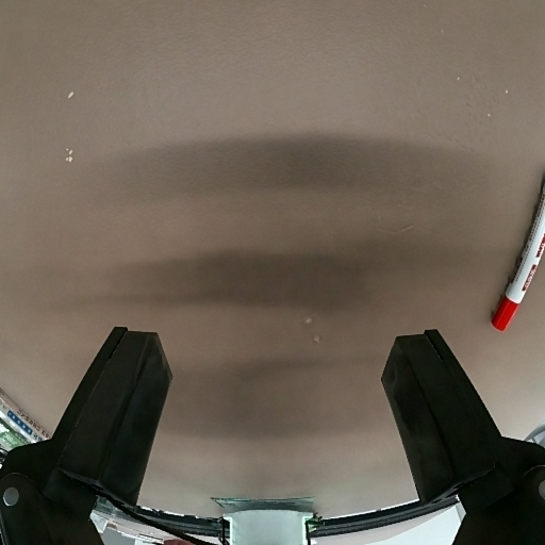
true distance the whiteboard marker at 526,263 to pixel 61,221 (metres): 0.34
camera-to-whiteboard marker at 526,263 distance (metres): 0.15
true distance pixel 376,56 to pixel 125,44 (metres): 0.14
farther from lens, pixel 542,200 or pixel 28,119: pixel 542,200
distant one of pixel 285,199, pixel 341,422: pixel 341,422
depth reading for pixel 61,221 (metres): 0.15
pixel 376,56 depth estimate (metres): 0.11
